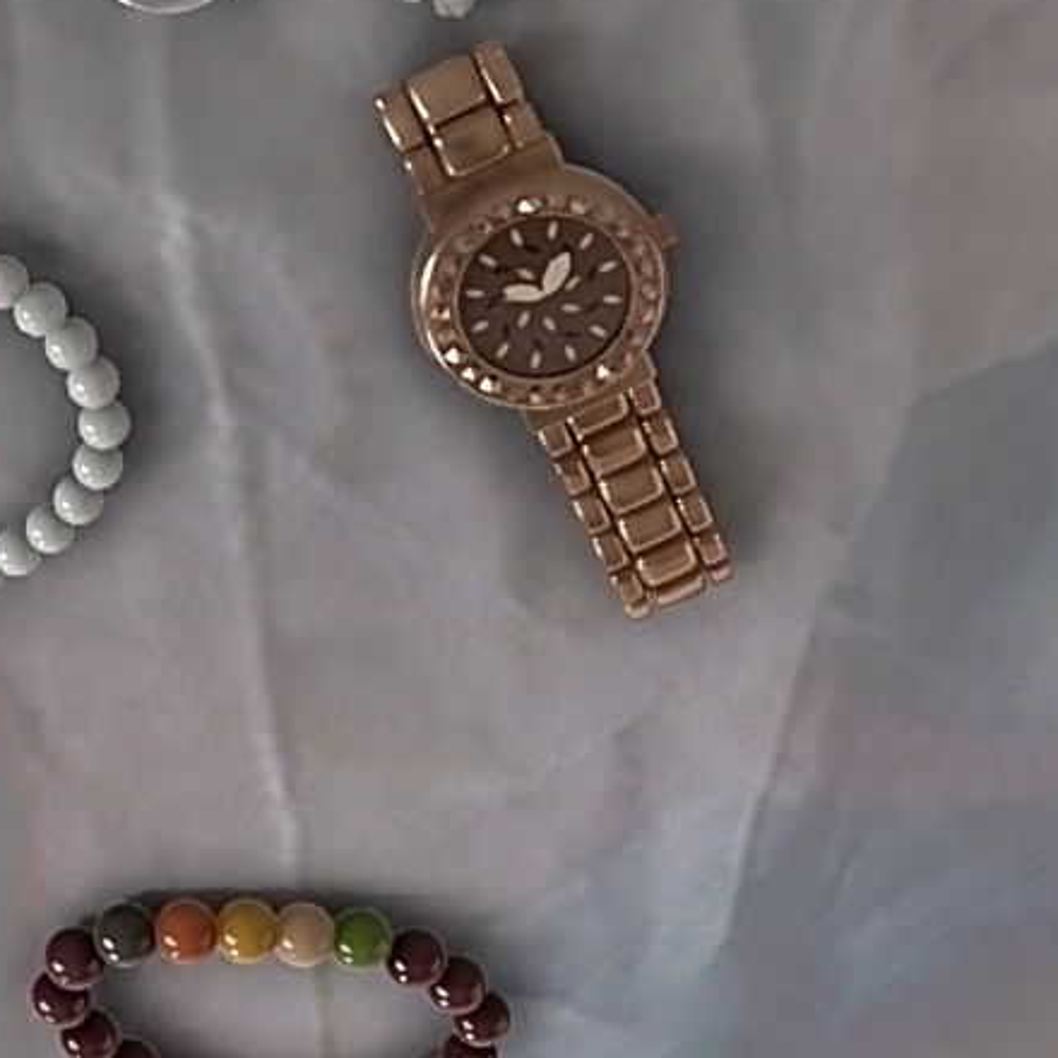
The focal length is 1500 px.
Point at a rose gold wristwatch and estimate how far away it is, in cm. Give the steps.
Pixel: (566, 308)
Endpoints: (456, 384), (668, 279)
Size in pixels = √((668 − 456)² + (384 − 279)²) = 237 px
Physical size ≈ 2.9 cm
Distance = focal length × physical size / size in pixels = 1500 × 2.9 / 237 = 18.4 cm
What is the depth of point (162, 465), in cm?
19.4
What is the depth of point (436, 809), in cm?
23.5
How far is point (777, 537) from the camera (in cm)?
22.1
